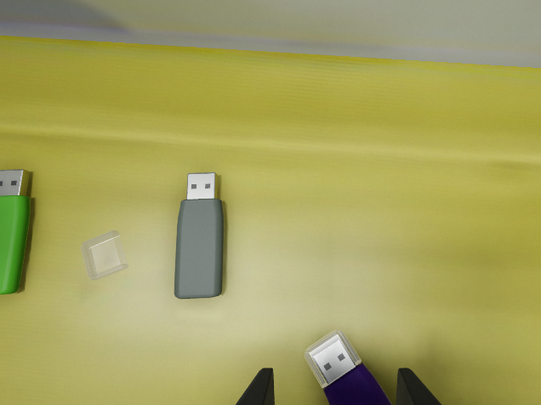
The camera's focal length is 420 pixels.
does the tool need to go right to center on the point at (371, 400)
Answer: Yes.
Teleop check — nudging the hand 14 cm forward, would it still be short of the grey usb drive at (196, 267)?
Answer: No.
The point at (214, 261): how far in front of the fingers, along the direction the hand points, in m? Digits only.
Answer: 0.060
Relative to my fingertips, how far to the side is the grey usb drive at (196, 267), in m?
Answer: left by 0.053
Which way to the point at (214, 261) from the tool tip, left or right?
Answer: left
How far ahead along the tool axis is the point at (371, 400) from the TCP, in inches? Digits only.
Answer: 1.3
